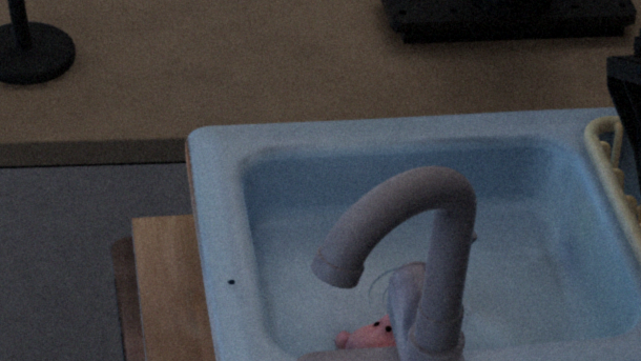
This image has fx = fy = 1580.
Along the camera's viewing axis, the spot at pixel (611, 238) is 89.4cm out.
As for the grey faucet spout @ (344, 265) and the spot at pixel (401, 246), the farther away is the spot at pixel (401, 246).
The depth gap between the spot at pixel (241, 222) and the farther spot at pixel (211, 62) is 31.2cm.
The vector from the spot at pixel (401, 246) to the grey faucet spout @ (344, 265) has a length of 30.9cm.
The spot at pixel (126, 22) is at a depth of 122.7cm.
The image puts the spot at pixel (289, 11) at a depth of 125.4cm.
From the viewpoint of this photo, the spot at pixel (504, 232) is 97.2cm away.
